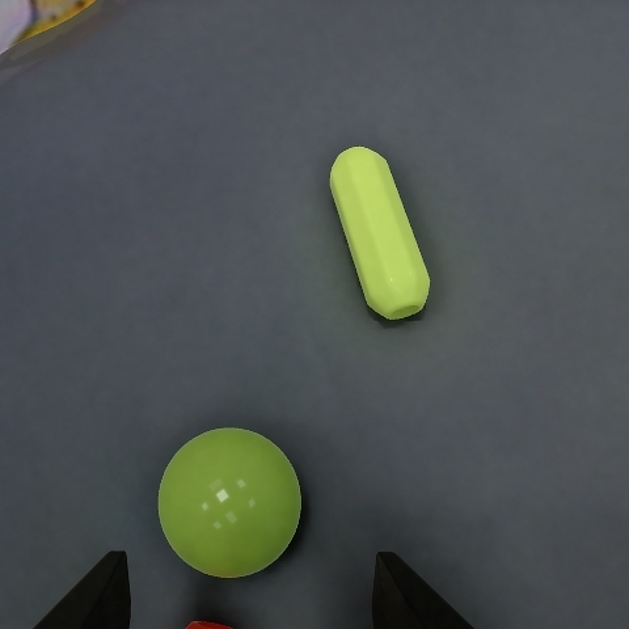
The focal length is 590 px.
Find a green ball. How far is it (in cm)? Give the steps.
Location: (223, 486)
Edge pixels: (229, 428), (229, 577)
Apparent span = 577 - 428 = 149 px
True span: about 3.4 cm
Distance = focal length * true span / apparent span = 590 * 3.4 / 149 = 13.5 cm
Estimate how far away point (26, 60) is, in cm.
23.2
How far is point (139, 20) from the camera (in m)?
0.233
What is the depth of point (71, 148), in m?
0.214
